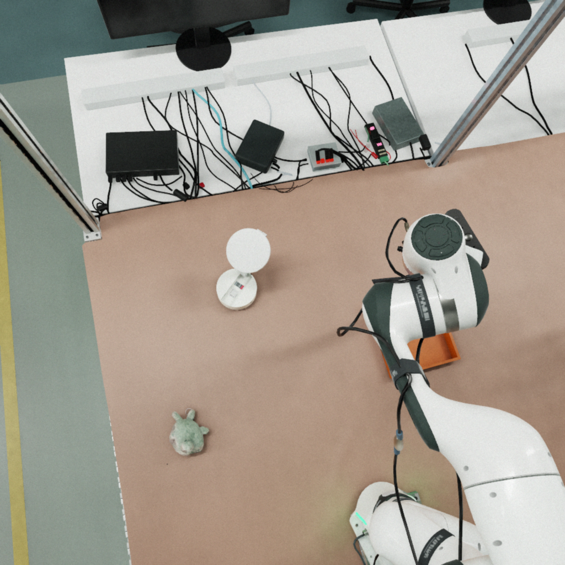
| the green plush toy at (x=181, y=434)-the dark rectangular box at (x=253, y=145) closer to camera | The green plush toy |
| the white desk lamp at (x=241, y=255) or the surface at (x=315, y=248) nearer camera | The white desk lamp at (x=241, y=255) |
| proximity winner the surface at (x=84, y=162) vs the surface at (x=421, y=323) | The surface at (x=421, y=323) |
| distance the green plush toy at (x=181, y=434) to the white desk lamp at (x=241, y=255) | 0.50 m |
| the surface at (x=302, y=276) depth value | 1.35 m |
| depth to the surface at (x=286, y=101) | 1.54 m |
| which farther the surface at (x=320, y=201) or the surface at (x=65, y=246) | The surface at (x=65, y=246) |
